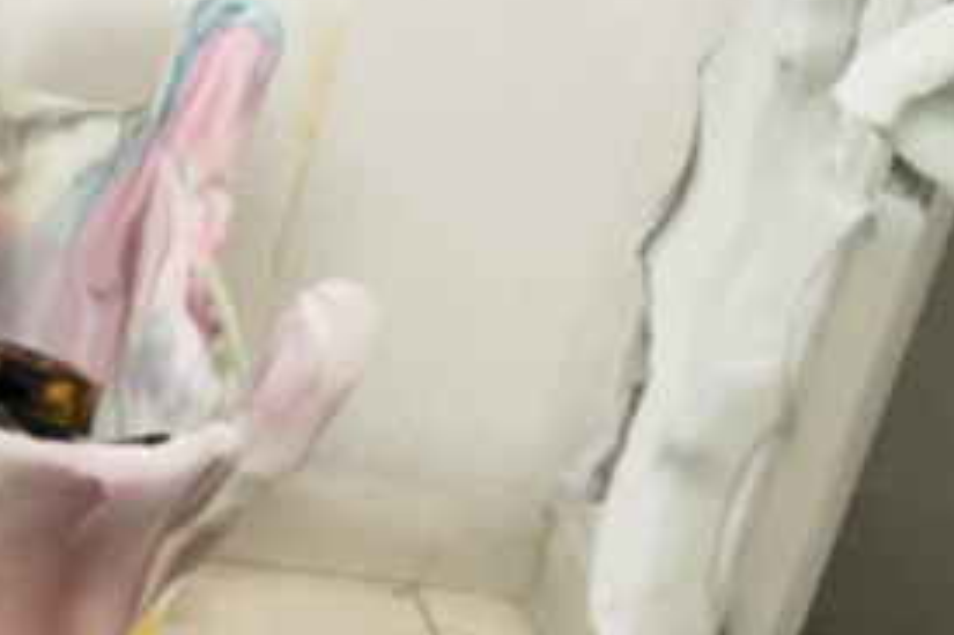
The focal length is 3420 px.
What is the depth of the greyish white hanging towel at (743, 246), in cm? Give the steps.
True size ≈ 12.2 cm
Edge pixels: (652, 218), (817, 269)
Apparent size = √((817 − 652)² + (269 − 218)²) = 173 px
Distance from the camera = focal length × true size / apparent size = 3420 × 12.2 / 173 = 241.2 cm
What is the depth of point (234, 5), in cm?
251.9
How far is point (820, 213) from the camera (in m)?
2.349
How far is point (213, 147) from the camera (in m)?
2.518
